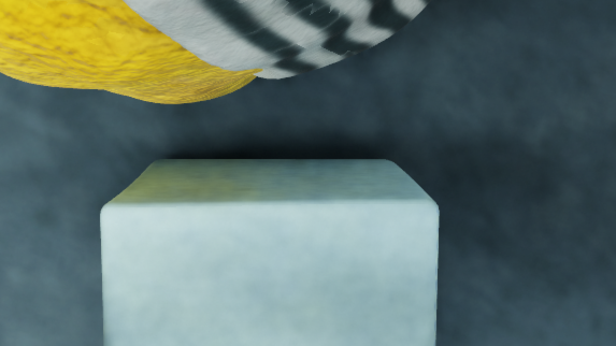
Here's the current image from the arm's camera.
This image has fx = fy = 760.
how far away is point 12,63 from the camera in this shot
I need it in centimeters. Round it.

14 centimeters.

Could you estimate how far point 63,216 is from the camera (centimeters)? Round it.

22 centimeters.

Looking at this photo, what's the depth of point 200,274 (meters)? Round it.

0.15 meters.

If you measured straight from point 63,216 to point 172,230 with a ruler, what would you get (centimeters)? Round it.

8 centimeters.

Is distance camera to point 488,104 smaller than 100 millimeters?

Nope.

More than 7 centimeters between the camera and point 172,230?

Yep.

